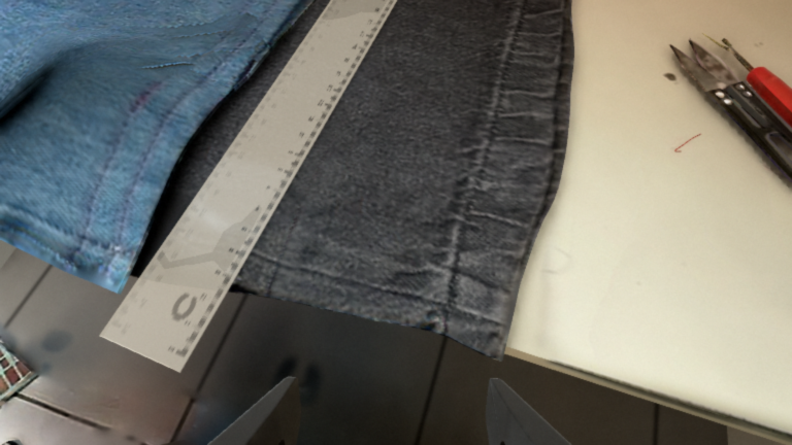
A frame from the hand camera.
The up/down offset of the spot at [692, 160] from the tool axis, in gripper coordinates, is 4.5cm up.
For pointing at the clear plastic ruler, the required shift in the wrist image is up.
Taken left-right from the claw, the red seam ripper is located 18.7cm right.
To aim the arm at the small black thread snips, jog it 16.0cm right and 8.1cm up.
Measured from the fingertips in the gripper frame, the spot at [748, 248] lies 15.1cm right, 1.3cm up and 6.9cm forward.
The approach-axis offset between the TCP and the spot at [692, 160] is 10.1cm.
